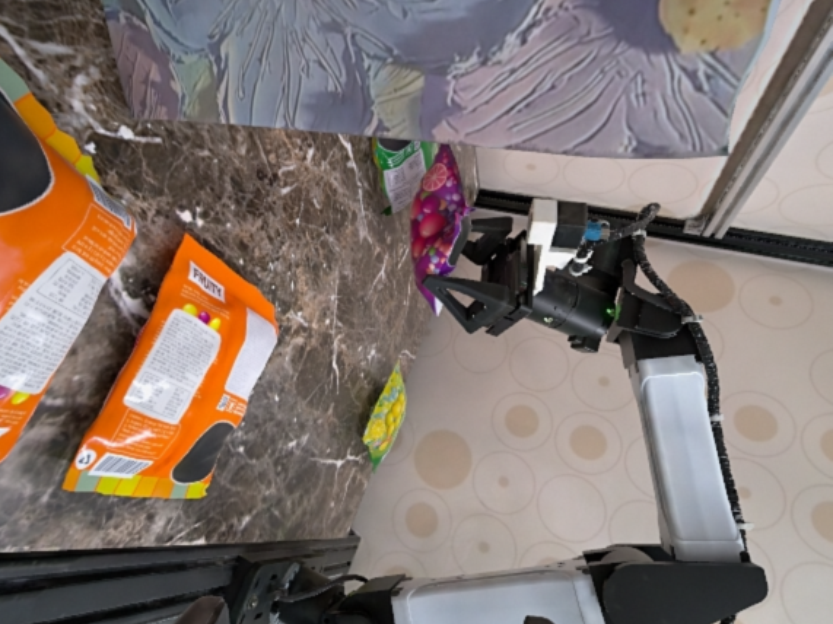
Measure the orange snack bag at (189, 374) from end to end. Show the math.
Physical size ≈ 15.9 cm
Endpoints: (130, 495), (239, 276)
Size in the image = √((239 - 130)² + (495 - 276)²) = 245 px
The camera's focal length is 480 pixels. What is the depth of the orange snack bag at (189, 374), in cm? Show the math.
Distance from the camera = focal length × physical size / size in the image = 480 × 15.9 / 245 = 31.2 cm
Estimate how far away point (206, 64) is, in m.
0.22
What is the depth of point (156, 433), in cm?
29.0
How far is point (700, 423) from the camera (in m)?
0.44
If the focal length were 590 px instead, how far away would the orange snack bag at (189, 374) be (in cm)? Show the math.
Distance from the camera = focal length × physical size / size in the image = 590 × 15.9 / 245 = 38.3 cm
